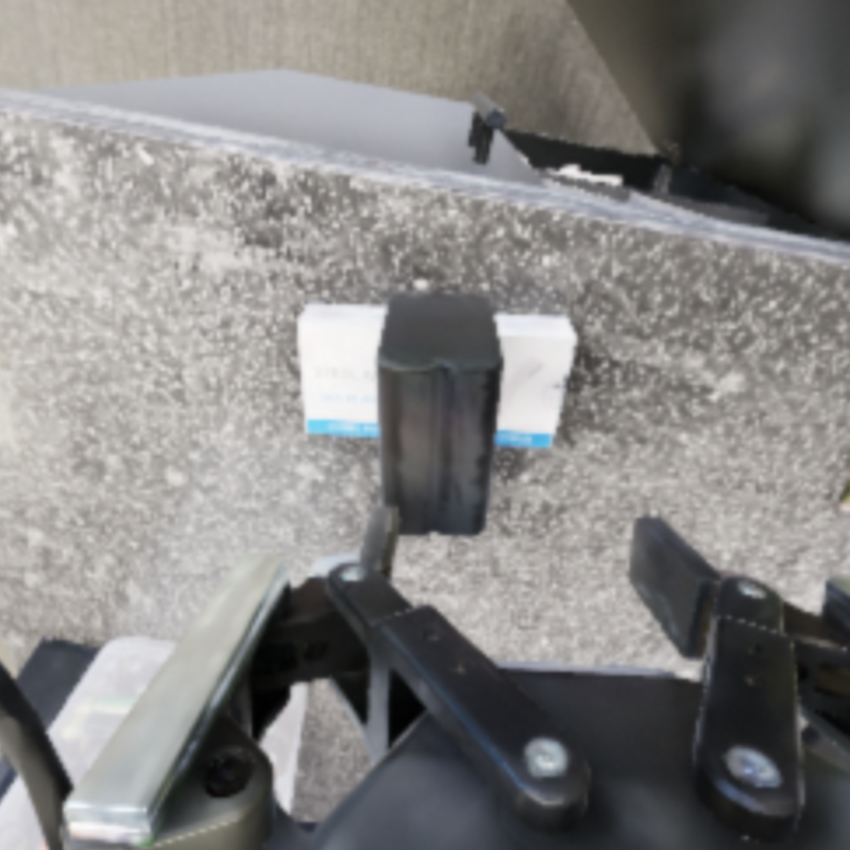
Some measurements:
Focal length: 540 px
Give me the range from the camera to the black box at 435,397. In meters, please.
In this image, the depth of the black box at 435,397 is roughly 0.163 m.
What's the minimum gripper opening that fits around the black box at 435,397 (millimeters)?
In reality, the black box at 435,397 is 37 mm wide.
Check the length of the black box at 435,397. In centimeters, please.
The true length of the black box at 435,397, not its pixel size, is 8.7 cm.
